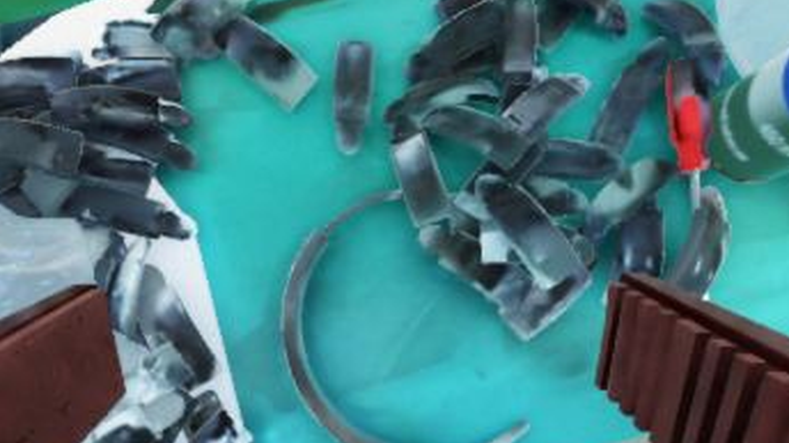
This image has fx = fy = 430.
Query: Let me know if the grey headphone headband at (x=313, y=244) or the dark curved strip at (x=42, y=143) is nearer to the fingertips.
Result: The grey headphone headband — that one's closer.
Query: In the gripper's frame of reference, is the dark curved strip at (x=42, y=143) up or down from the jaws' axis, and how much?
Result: In the gripper's frame, the vertical correction needed to align with the dark curved strip at (x=42, y=143) is 32 millimeters up.
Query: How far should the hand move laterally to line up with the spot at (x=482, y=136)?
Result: For the spot at (x=482, y=136): 73 millimeters right.
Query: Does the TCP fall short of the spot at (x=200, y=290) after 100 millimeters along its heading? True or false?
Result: True
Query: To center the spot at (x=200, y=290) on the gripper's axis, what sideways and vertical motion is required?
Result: In the gripper frame, pointing the fingers straight at the spot at (x=200, y=290) calls for a shift of 100 millimeters left and 56 millimeters down.
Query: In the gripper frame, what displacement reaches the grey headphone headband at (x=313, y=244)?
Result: It's 27 millimeters left, 25 millimeters down and 177 millimeters forward in the gripper's frame.
